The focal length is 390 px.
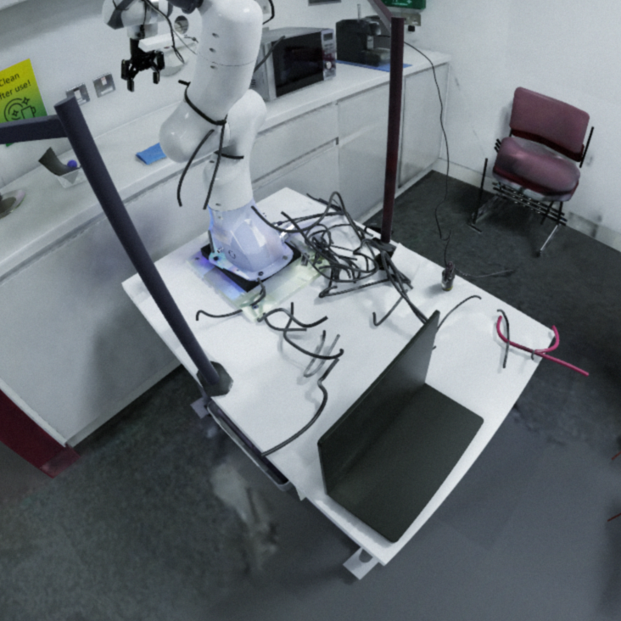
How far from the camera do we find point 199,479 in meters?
1.338

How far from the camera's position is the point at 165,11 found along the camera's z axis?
719mm

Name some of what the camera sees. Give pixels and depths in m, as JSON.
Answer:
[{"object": "drawer", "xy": [282, 143], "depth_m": 1.425}, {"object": "base cabinet door", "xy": [416, 97], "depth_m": 2.005}, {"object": "laptop", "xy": [402, 430], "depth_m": 0.648}]

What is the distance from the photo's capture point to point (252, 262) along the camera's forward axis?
34.93 inches

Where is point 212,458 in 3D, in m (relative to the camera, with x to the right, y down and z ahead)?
(-0.364, 0.567, 1.397)

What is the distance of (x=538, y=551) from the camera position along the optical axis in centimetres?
105.2

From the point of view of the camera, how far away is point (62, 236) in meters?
0.964

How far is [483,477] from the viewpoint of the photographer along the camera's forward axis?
1278 millimetres

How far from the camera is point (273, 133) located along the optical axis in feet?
4.479

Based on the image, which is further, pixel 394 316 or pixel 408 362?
pixel 394 316

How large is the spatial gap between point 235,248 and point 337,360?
36.2cm

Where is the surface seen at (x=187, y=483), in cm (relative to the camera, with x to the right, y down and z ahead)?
(-44.9, 65.3, 132.6)

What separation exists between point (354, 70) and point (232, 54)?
1.492 meters

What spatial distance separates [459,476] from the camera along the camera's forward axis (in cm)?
59.9

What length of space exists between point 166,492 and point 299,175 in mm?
1381

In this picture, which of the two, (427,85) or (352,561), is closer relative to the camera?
(352,561)

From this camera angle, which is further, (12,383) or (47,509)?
(47,509)

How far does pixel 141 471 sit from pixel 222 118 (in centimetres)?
130.2
